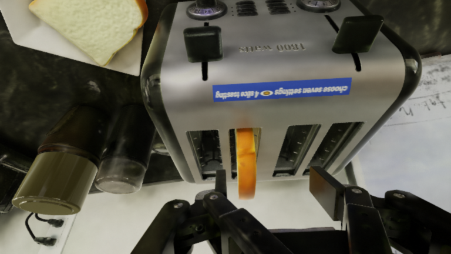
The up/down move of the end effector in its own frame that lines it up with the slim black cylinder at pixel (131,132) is 2.3 cm down.
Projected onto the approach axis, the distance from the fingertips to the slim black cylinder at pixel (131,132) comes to 24.7 cm.
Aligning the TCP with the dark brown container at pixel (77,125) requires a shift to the left.
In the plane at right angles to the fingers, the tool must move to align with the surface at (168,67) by 8.5 cm to the left and 8.7 cm up.
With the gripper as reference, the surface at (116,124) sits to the left.
